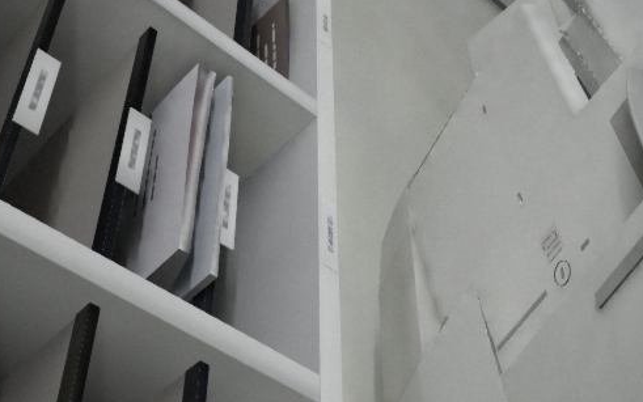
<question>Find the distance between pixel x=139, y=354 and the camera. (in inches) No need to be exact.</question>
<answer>Around 19 inches</answer>
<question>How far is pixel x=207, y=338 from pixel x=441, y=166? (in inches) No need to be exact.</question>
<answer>Around 19 inches</answer>
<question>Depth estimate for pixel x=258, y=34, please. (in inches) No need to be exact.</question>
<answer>Around 34 inches</answer>
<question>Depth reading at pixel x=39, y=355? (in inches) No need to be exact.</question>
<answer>Around 19 inches</answer>
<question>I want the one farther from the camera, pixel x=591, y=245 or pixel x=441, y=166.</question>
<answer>Pixel x=441, y=166</answer>
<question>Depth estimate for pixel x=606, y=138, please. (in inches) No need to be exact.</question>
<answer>Around 27 inches</answer>
